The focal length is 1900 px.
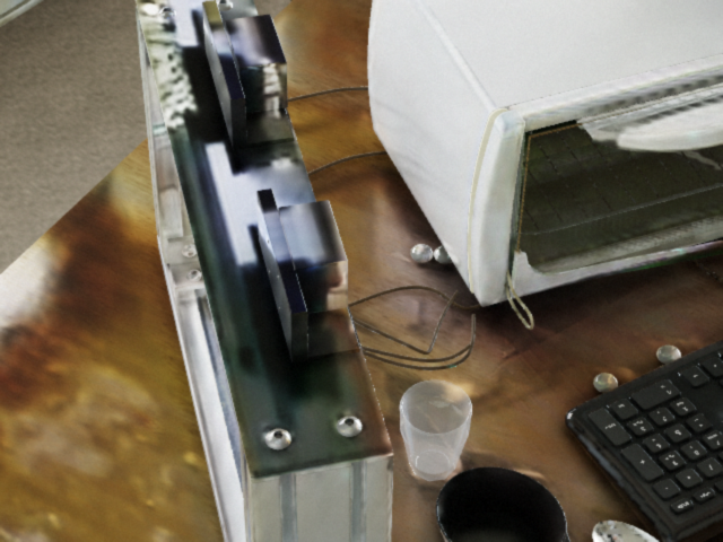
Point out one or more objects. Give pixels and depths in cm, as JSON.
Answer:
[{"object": "clear cup", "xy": [437, 440], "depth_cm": 131.7}]

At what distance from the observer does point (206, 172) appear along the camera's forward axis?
120.3 cm

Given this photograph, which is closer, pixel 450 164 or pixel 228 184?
pixel 228 184

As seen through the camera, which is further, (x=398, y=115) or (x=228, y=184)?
(x=398, y=115)

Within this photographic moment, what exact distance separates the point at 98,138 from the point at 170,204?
56.83 inches

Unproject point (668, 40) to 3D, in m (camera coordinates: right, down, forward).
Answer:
(0.225, -0.170, 1.398)

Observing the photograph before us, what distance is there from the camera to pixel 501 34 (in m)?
1.40

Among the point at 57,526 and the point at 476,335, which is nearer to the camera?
the point at 57,526

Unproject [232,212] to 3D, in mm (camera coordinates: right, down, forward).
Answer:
(-80, -36, 1178)

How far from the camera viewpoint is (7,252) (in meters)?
2.66

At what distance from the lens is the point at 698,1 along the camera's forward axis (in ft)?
4.70

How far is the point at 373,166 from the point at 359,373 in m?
0.52

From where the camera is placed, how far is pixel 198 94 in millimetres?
1255

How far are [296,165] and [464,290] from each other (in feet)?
1.06

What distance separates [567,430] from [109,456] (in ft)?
1.10

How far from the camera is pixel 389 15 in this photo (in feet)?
4.84

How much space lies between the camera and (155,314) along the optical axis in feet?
4.84

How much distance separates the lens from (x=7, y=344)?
57.12 inches
